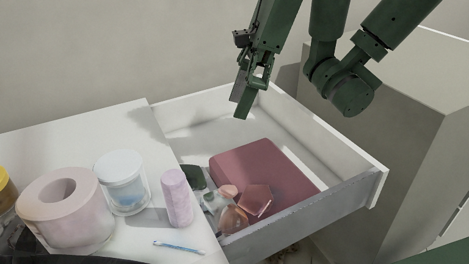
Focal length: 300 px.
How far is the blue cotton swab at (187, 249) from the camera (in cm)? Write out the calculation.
Physical span: about 8.2 cm
Opposite edges: (153, 242), (206, 253)
Span in the image = sqrt((206 - 153)^2 + (253 - 242)^2) = 54 px
Depth = focal length * physical span / span in the image = 300 * 8.2 / 54 = 45.6 cm
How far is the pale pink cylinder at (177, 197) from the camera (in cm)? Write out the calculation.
Physical span: about 3.8 cm
Opposite edges: (164, 200), (189, 195)
Span in the image = sqrt((189 - 164)^2 + (200 - 195)^2) = 25 px
Depth = focal length * physical span / span in the image = 300 * 3.8 / 25 = 45.6 cm
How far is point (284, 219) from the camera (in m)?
0.494
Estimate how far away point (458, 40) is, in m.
0.897
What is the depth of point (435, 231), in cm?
111.7
